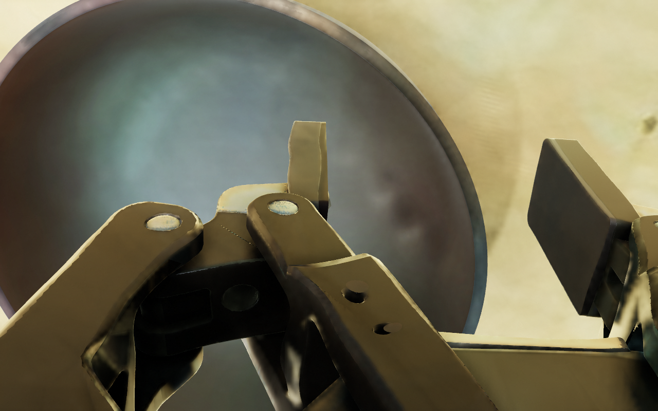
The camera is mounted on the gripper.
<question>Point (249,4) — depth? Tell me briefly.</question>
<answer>From the viewpoint of this photo, point (249,4) is 23.0 cm away.</answer>
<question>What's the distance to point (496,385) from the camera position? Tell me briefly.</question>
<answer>The depth of point (496,385) is 9.0 cm.</answer>
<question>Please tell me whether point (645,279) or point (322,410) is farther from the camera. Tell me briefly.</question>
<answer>From the camera's viewpoint, the farther of point (645,279) and point (322,410) is point (645,279).</answer>
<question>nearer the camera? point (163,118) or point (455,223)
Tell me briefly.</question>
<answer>Between point (455,223) and point (163,118), the nearer to the camera turns out to be point (455,223).</answer>
